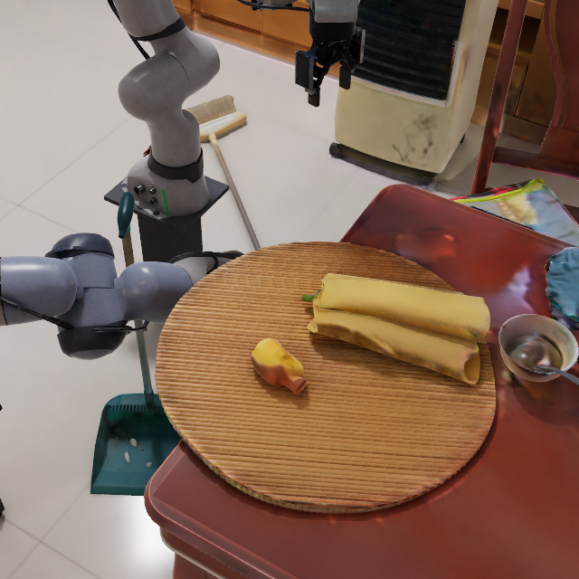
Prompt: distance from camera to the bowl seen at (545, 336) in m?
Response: 1.23 metres

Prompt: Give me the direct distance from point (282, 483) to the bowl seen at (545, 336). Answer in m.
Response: 0.46 metres

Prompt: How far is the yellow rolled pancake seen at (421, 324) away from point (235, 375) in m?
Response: 0.28 metres

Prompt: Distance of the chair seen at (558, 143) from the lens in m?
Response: 1.88 metres

